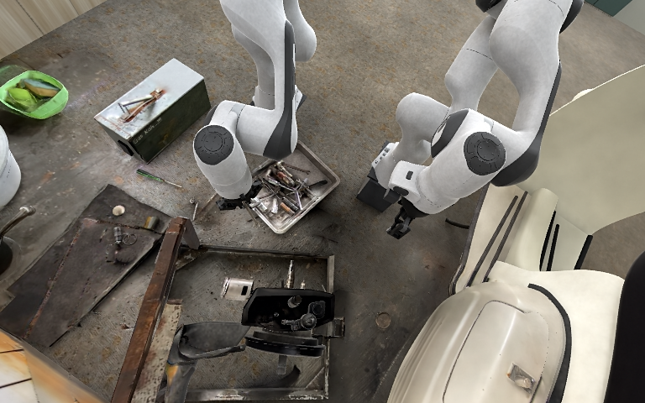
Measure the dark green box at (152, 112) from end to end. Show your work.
True size ≈ 42.2 cm
Endpoints: (117, 144), (197, 73)
Apparent size = √((197 - 117)² + (144 - 73)²) = 107 px
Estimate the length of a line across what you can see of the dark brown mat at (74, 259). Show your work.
True size ≈ 27.4 cm
Endpoints: (55, 241), (109, 293)
Apparent size = √((109 - 55)² + (293 - 241)²) = 75 px
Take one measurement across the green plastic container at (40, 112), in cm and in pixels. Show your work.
True size ≈ 19.0 cm
Endpoints: (24, 114), (44, 73)
Apparent size = √((44 - 24)² + (114 - 73)²) = 46 px
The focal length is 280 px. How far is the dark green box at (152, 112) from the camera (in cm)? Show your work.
Depth = focal length × true size / apparent size = 280 × 42.2 / 107 = 110.4 cm
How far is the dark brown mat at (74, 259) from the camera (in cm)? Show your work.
Depth = focal length × true size / apparent size = 280 × 27.4 / 75 = 102.3 cm
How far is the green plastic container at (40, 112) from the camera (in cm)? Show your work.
Depth = focal length × true size / apparent size = 280 × 19.0 / 46 = 115.7 cm
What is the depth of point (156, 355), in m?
0.604
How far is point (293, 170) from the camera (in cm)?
127.9
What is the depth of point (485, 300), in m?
0.651
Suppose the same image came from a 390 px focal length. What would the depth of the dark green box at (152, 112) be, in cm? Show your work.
Depth = focal length × true size / apparent size = 390 × 42.2 / 107 = 153.8 cm
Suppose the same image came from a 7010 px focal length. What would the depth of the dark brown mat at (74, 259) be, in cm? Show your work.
Depth = focal length × true size / apparent size = 7010 × 27.4 / 75 = 2561.0 cm
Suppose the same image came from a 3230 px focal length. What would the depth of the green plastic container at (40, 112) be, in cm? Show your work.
Depth = focal length × true size / apparent size = 3230 × 19.0 / 46 = 1334.1 cm
